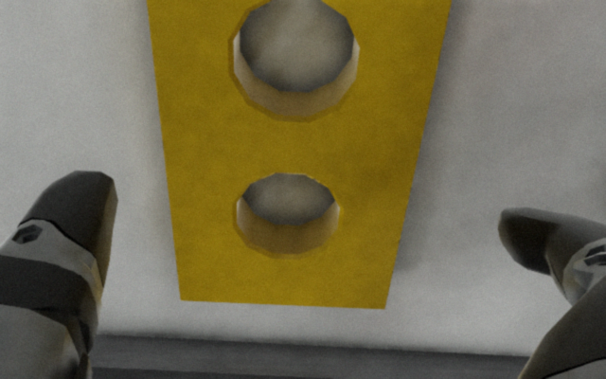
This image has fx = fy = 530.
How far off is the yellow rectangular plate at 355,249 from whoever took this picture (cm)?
approx. 13.7 cm
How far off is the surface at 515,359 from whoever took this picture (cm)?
approx. 18.2 cm
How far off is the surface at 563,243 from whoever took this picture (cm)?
approx. 7.9 cm
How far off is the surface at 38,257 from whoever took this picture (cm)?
approx. 7.8 cm
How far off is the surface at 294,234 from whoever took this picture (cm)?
approx. 14.5 cm
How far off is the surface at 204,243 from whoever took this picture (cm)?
approx. 13.5 cm
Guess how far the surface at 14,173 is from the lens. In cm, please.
approx. 14.1 cm
